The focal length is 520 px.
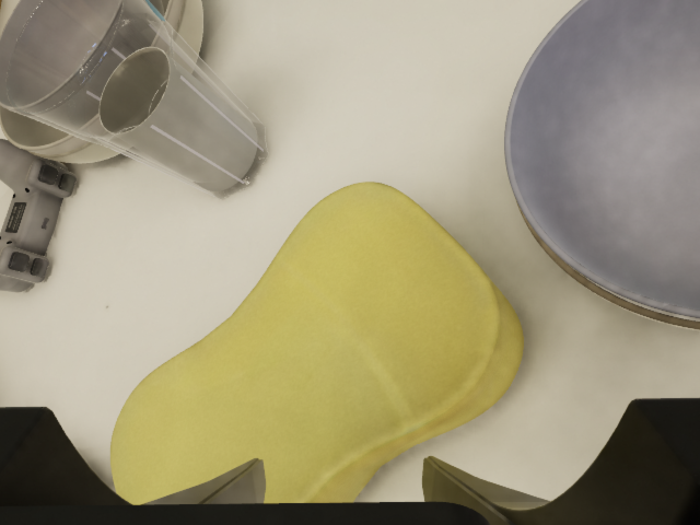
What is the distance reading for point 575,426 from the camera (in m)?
0.249

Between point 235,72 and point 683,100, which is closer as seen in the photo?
point 683,100

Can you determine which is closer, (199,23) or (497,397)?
(497,397)

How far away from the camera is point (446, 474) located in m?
0.125

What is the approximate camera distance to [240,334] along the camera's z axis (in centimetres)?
27.0

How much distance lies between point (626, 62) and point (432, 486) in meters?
0.211

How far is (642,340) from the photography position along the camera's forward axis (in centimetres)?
24.7

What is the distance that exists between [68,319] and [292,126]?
25.2 cm

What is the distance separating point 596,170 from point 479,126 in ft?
0.273

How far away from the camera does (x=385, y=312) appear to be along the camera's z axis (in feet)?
0.780

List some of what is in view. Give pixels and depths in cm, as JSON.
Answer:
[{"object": "grey game controller", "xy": [34, 232], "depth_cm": 46.3}, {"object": "clear drinking glass", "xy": [150, 78], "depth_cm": 27.9}]

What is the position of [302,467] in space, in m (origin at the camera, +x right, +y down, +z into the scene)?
(-0.021, 0.092, 0.233)

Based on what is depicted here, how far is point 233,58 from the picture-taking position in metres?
0.436

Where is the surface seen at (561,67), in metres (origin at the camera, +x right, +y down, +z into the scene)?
(0.093, -0.086, 0.232)

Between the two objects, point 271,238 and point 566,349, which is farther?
point 271,238

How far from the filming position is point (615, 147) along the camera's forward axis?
0.254 meters

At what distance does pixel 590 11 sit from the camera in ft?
0.723

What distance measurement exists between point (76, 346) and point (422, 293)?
1.064 feet
